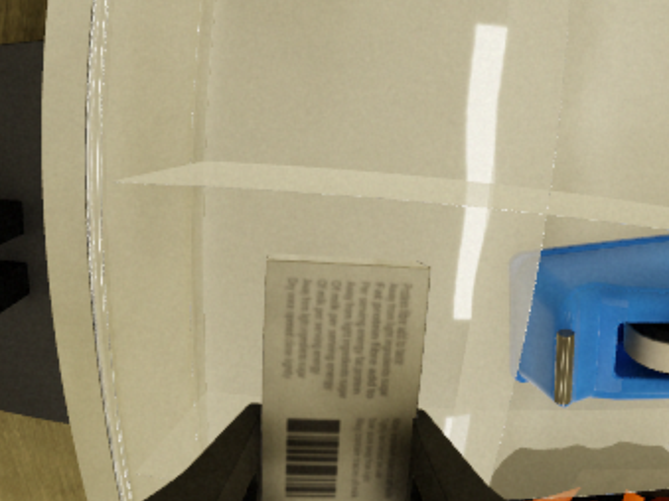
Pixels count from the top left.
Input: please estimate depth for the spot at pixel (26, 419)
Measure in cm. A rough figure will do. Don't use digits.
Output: One hundred nine centimetres.
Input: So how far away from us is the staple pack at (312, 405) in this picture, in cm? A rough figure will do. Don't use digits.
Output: Ten centimetres.
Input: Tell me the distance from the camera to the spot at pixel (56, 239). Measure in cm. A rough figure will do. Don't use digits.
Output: Twenty centimetres.
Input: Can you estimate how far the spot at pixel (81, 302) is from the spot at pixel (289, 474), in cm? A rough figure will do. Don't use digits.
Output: Fourteen centimetres.
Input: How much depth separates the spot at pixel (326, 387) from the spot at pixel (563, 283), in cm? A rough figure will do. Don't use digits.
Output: Seven centimetres.
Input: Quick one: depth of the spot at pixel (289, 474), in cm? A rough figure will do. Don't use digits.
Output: Ten centimetres.
